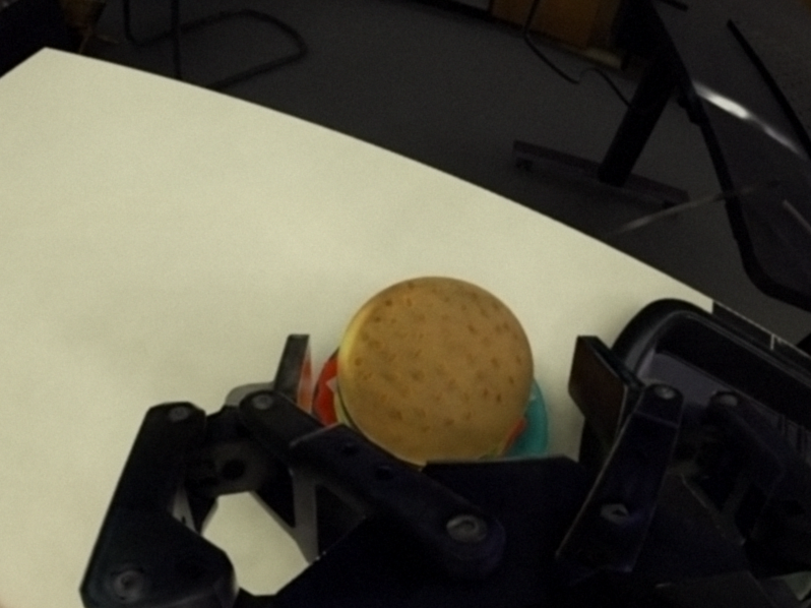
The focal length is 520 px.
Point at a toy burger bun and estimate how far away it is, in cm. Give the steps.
Location: (432, 340)
Edges: (338, 382), (532, 356)
Span in pixels = √((532 - 338)² + (382 - 356)²) = 196 px
Physical span ≈ 6.4 cm
Depth = focal length × physical span / span in pixels = 520 × 6.4 / 196 = 17.0 cm
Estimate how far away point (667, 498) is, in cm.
19.5
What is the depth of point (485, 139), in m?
1.586
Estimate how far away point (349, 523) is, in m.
0.100
